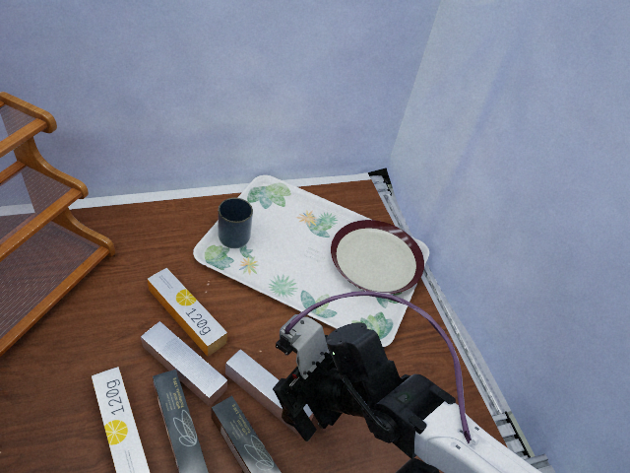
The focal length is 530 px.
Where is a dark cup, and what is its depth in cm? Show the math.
Position in the image: (227, 231)
Opposite edges: (235, 197), (235, 248)
Span in pixels = 248 - 197 = 51 px
Actual span: about 10.6 cm
Depth = focal length * actual span / span in pixels = 530 * 10.6 / 51 = 110.2 cm
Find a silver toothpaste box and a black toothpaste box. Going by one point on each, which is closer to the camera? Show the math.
Silver toothpaste box: pixel (190, 364), depth: about 90.3 cm
Black toothpaste box: pixel (187, 450), depth: about 80.2 cm
Compare the depths: 80.2 < 90.3
Closer to the camera: black toothpaste box
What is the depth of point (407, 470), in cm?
73.2
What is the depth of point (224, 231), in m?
1.08
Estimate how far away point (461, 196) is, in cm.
106.8
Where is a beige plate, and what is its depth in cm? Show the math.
Position in the image: (382, 268)
Opposite edges: (330, 249), (424, 263)
Span in pixels = sqrt((424 - 330)^2 + (263 - 249)^2) = 95 px
Actual span: about 20.3 cm
Depth = focal length * actual span / span in pixels = 530 * 20.3 / 95 = 113.3 cm
